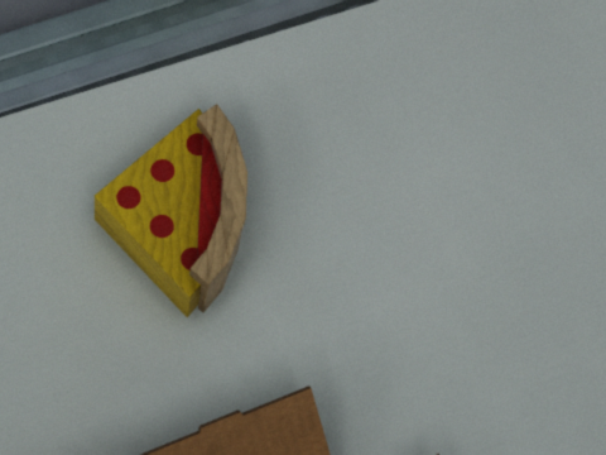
- i need the depth for the slice at x=150, y=218
- 1073mm
- What's the z-distance of the surface at x=433, y=278 from the camera?
- 1115mm
- Quick one: depth of the surface at x=280, y=145?
- 1131mm
- I'd like the distance from the camera to the surface at x=303, y=201.
- 1122mm
- Camera-to-surface at x=561, y=244 range?
- 1127mm
- Please tell me the depth of the surface at x=104, y=430 as seen from the camera.
- 1075mm
